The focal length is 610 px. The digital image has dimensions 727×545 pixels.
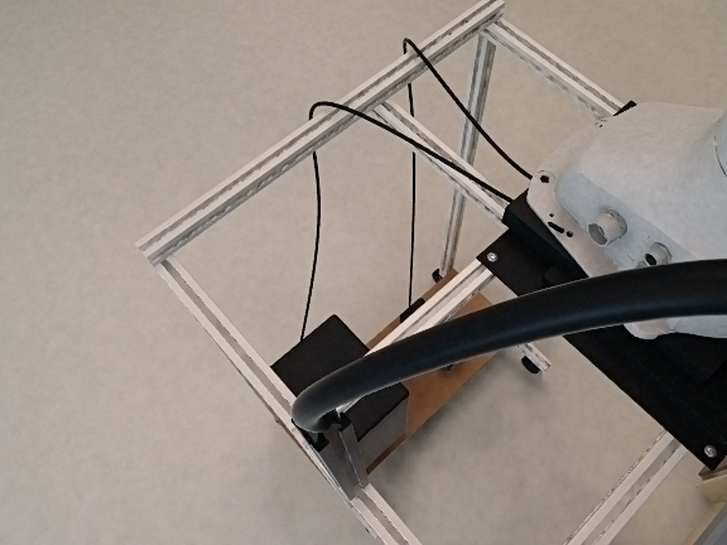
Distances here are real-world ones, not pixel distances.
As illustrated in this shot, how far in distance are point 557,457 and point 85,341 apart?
99.2 centimetres

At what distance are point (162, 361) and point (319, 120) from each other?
84.8cm

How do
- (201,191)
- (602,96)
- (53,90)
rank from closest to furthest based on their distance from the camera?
(602,96), (201,191), (53,90)

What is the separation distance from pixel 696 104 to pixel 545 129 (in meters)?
0.395

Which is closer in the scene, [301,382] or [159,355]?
[301,382]

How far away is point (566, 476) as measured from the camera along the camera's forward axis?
3.762 ft

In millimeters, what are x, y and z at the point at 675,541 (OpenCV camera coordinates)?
(566, 488, 1088)

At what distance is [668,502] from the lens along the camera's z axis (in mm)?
1117

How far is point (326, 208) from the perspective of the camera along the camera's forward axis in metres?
1.430

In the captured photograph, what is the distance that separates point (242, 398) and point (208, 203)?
0.749 m

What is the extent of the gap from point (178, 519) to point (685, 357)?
3.257ft

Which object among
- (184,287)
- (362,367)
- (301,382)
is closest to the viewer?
(362,367)

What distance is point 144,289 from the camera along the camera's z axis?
1361 mm

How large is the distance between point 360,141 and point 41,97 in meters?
0.841

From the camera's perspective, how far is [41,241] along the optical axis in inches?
56.14

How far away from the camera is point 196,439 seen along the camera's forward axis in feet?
3.978

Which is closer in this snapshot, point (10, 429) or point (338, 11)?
point (10, 429)

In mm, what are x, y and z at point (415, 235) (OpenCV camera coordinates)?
(120, -85, 1388)

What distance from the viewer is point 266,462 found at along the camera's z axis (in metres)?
1.187

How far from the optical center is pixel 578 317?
0.452 ft

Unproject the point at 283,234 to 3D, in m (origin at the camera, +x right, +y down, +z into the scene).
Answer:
(-0.182, -0.088, 1.406)

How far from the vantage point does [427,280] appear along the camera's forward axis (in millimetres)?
1338

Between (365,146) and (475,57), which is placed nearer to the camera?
(475,57)
